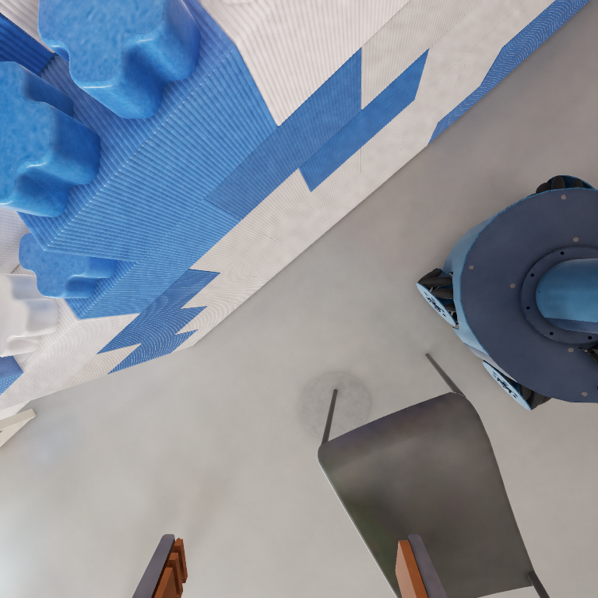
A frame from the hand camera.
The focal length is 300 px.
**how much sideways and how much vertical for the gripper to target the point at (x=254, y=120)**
For the TCP to aim directly at the point at (x=254, y=120), the required in-plane correction is 2.2in to the left and 8.9in up.

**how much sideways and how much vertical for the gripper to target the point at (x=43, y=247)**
For the TCP to aim directly at the point at (x=43, y=247), the required in-plane correction is 11.2in to the left and 2.8in up.

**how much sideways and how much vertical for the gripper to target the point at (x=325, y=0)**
For the TCP to aim directly at the point at (x=325, y=0), the required in-plane correction is 1.2in to the right and 12.6in up.

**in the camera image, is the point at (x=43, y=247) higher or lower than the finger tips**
In the camera image, the point at (x=43, y=247) appears higher than the finger tips.

